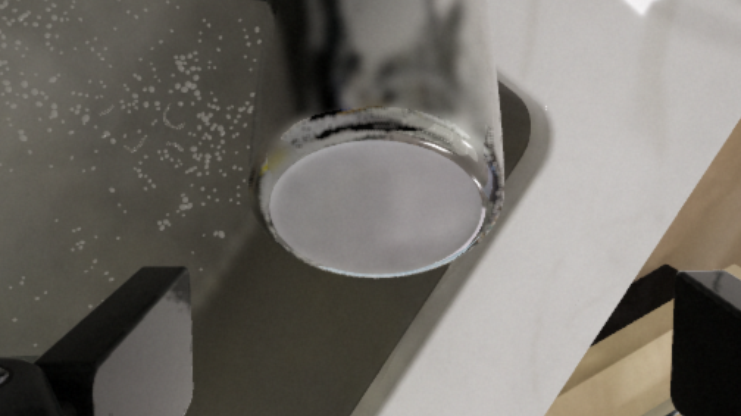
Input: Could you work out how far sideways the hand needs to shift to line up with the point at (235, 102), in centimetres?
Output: 10.8 centimetres to the left
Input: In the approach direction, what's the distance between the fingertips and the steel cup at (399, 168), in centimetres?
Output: about 2.9 centimetres
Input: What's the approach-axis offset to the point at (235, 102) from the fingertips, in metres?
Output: about 0.385 metres
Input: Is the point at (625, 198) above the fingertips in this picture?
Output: yes
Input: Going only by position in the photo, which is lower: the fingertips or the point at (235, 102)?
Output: the fingertips
